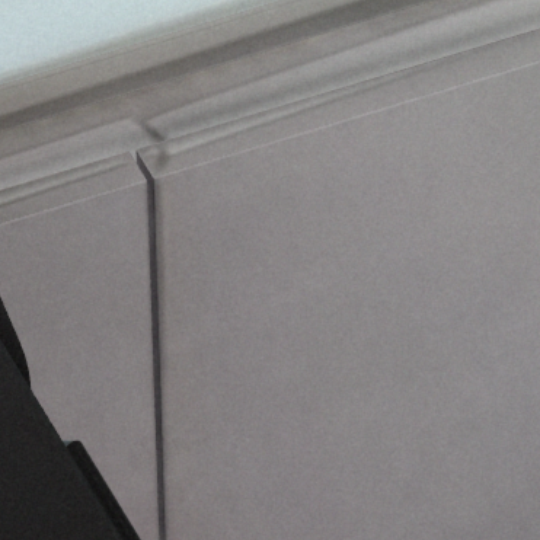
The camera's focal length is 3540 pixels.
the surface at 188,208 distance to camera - 3.9ft
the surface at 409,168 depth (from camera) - 4.0ft
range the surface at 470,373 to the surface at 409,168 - 0.4ft
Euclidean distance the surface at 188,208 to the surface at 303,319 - 0.3ft
